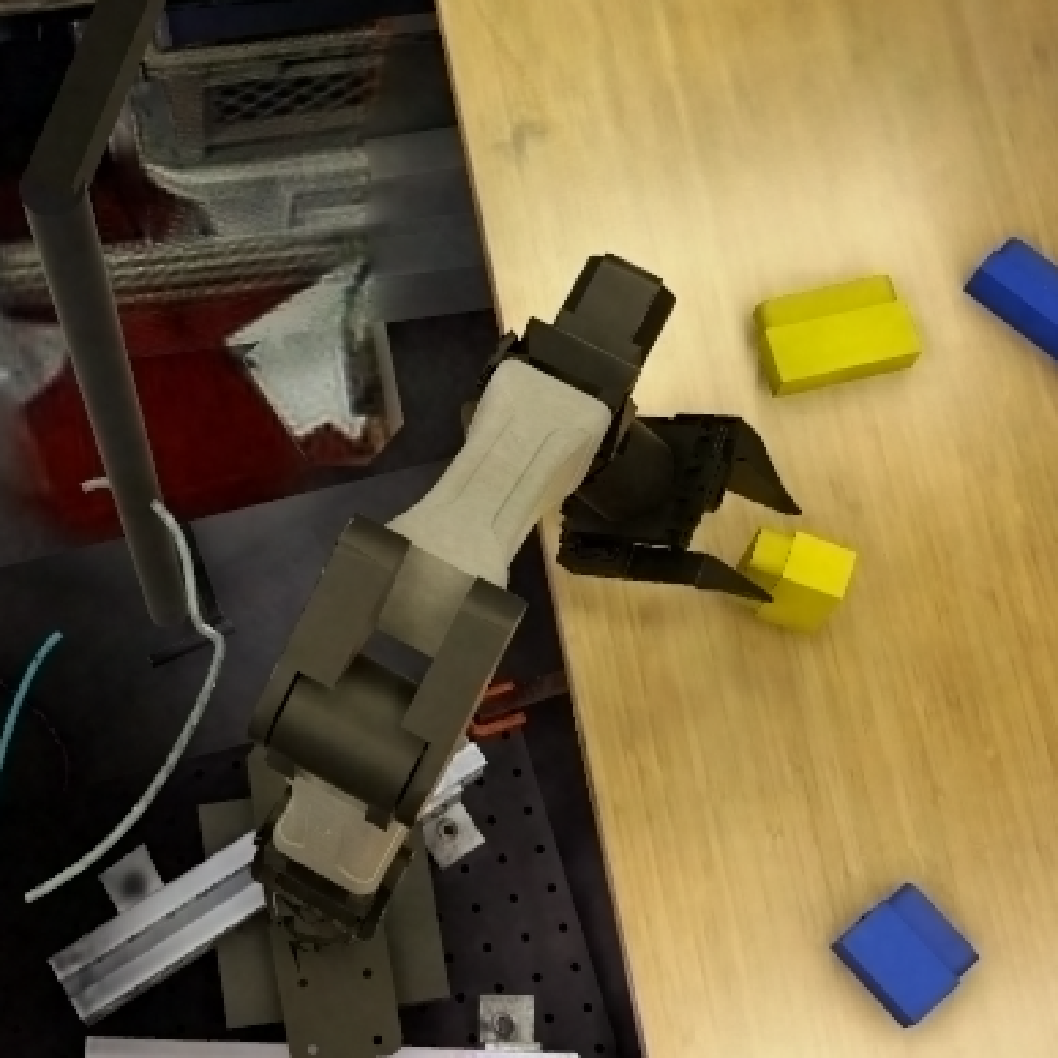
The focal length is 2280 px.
the small blue block near column 912, row 974 physical width ... 0.06m
depth to the small blue block near column 912, row 974 ... 1.35m
d(the small blue block near column 912, row 974, the yellow block near column 783, row 571) ... 0.25m
